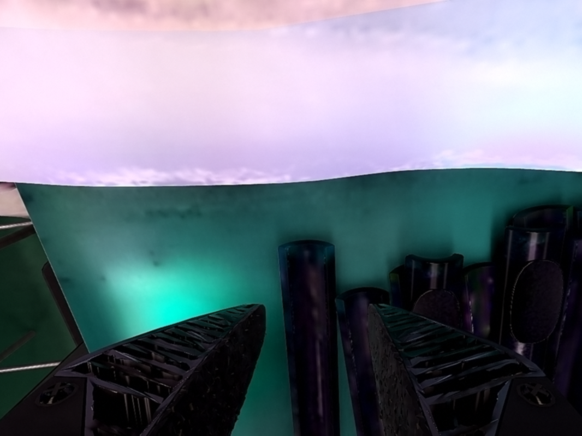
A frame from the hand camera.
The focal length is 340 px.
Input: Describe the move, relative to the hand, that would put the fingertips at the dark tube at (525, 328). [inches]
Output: right: 3.1; down: 0.6; forward: 0.7
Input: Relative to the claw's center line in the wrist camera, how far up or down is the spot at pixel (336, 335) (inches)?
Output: down: 1.0
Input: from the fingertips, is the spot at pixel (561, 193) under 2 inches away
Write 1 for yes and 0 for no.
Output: 0
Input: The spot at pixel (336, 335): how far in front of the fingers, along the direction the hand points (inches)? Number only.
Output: 1.1
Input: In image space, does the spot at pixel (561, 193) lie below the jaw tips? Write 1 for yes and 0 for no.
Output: 0
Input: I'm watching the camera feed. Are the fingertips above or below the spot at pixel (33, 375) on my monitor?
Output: above
